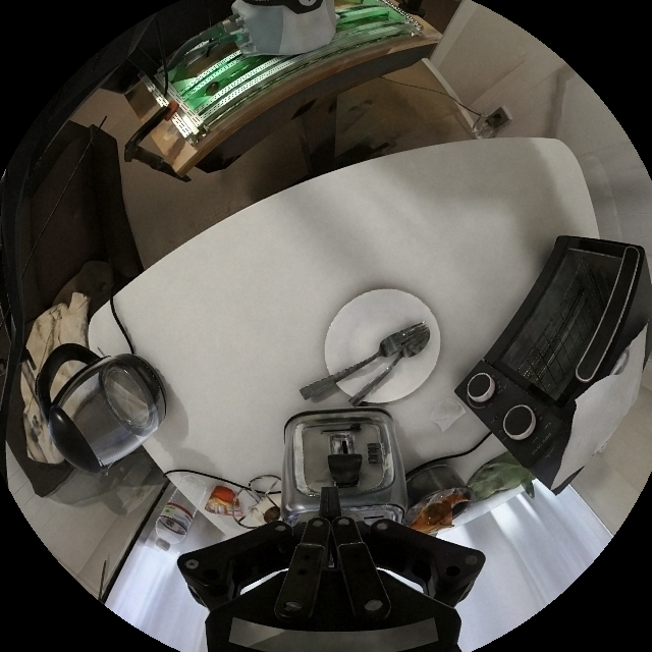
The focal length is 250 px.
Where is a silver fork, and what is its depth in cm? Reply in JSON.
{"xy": [389, 344], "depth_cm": 34.3}
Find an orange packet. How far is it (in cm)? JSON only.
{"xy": [442, 507], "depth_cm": 29.7}
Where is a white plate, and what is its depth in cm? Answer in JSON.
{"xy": [345, 346], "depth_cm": 34.9}
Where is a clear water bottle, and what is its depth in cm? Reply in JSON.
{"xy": [179, 520], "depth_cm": 30.7}
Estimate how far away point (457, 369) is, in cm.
36.5
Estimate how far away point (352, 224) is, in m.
0.316
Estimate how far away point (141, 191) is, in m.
0.941
